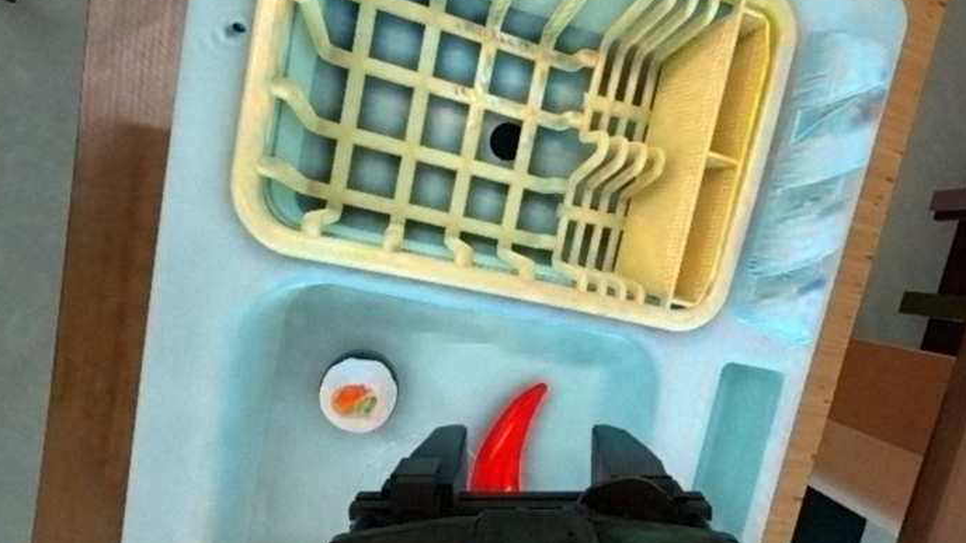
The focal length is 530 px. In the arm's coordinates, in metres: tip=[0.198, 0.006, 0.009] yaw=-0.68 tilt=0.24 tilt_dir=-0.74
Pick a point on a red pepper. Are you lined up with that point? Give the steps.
Red pepper: pixel (499, 459)
Where the gripper would land: (490, 396)
Offset right in the picture ≈ 0.000 m
Offset up in the picture ≈ -0.026 m
Picture right, in the arm's axes = (cos(yaw), sin(yaw)) = (cos(-0.68), sin(-0.68)) = (0.778, -0.629)
Picture up, in the arm's axes = (-sin(yaw), cos(yaw)) = (0.629, 0.778)
Move = offset right × picture right + offset up × picture up = 0.000 × (0.778, -0.629) + (-0.026) × (0.629, 0.778) = (-0.016, -0.020) m
New position = tip + move = (0.198, 0.006) + (-0.016, -0.020) = (0.182, -0.014) m
Distance to move = √((-0.016)² + (-0.020)²) = 0.026 m
Lined up (within 0.02 m)? 0.026 ≥ 0.02, so no
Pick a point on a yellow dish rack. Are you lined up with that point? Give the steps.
Yellow dish rack: pixel (716, 103)
Where the gripper would land: (490, 396)
Offset right in the picture ≈ 0.075 m
Offset up in the picture ≈ 0.128 m
Picture right, in the arm's axes = (cos(yaw), sin(yaw)) = (cos(-0.68), sin(-0.68)) = (0.778, -0.629)
Picture up, in the arm's axes = (-sin(yaw), cos(yaw)) = (0.629, 0.778)
Move = offset right × picture right + offset up × picture up = 0.075 × (0.778, -0.629) + 0.128 × (0.629, 0.778) = (0.139, 0.052) m
New position = tip + move = (0.198, 0.006) + (0.139, 0.052) = (0.337, 0.058) m
Distance to move = √(0.139² + 0.052²) = 0.148 m
Lined up (within 0.02 m)? 0.148 ≥ 0.02, so no
